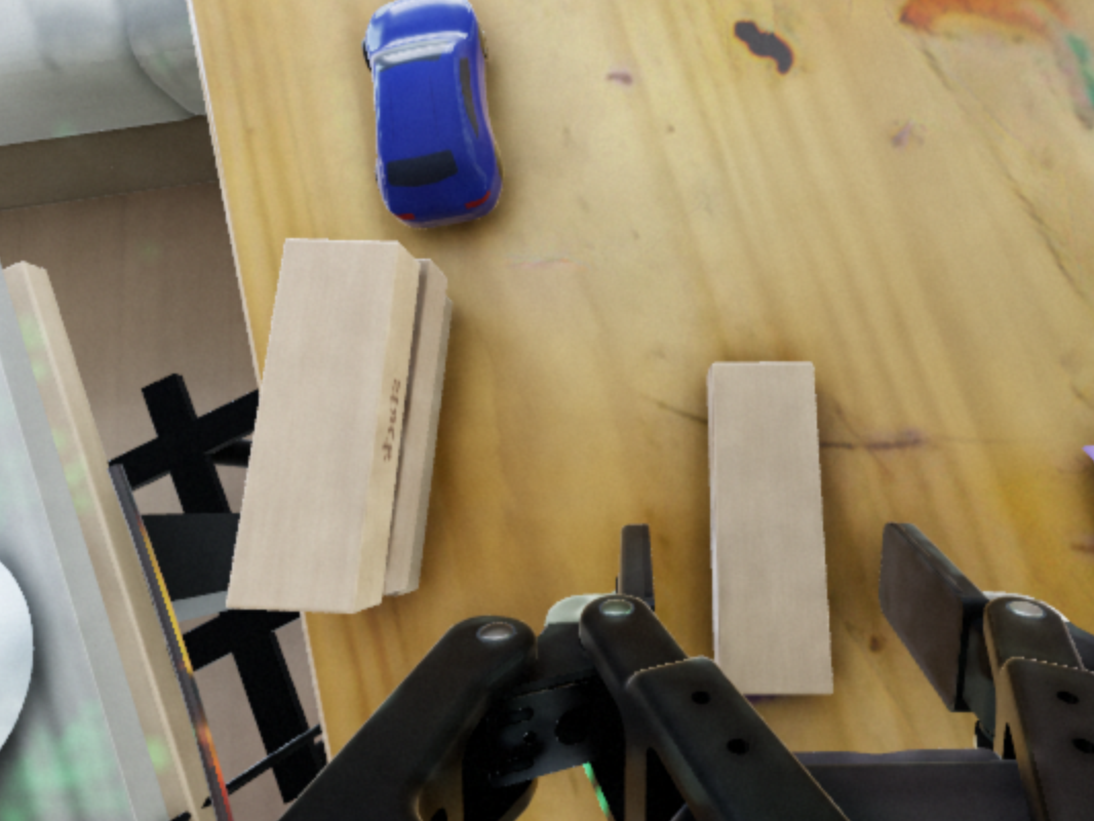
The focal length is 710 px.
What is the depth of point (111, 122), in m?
1.015
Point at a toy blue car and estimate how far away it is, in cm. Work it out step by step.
Location: (423, 173)
Opposite edges: (375, 117), (486, 102)
Size in pixels = sqrt((486 - 375)**2 + (117 - 102)**2) = 112 px
Real size ~ 3.0 cm
Depth = focal length * real size / size in pixels = 710 * 3.0 / 112 = 19.0 cm
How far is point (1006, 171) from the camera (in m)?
0.201
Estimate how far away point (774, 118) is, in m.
0.206
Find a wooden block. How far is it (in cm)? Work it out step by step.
Location: (762, 528)
Opposite edges: (759, 363), (774, 693)
Size in pixels = sqrt((774 - 759)**2 + (693 - 363)**2) = 330 px
Real size ~ 7.4 cm
Depth = focal length * real size / size in pixels = 710 * 7.4 / 330 = 15.9 cm
